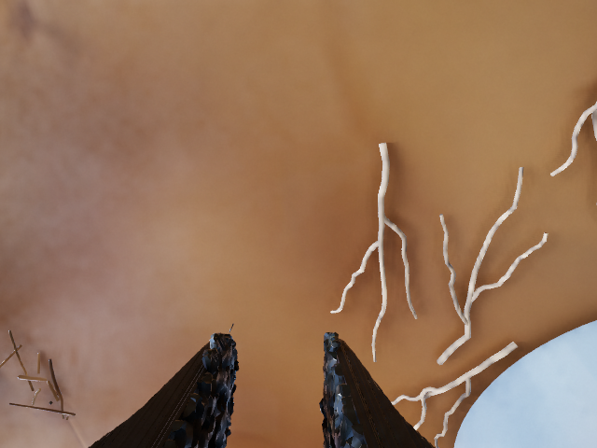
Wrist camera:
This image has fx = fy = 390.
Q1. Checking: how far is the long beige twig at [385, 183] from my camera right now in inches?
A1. 7.5

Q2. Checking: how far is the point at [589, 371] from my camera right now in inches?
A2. 7.8

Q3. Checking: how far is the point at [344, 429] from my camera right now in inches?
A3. 2.5

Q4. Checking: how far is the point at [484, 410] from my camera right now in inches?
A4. 9.5

